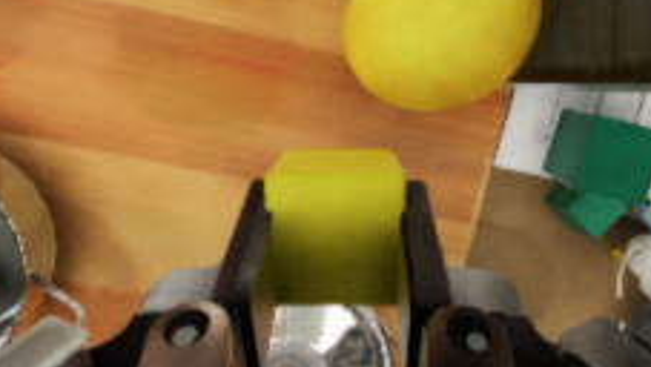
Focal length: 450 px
Checking: how far is pixel (534, 356) from the green cube @ (592, 150)?
A. 0.252 meters
B. 0.120 meters
B
What's the range from the camera to the green cube @ (592, 150)?
A. 0.107 meters
B. 0.158 meters
B
Estimate the camera's range to the yellow cube @ (314, 239).
A. 0.062 meters
B. 0.095 meters
B
Which is the more distant of pixel (615, 136) and pixel (534, 356)?
A. pixel (534, 356)
B. pixel (615, 136)
B
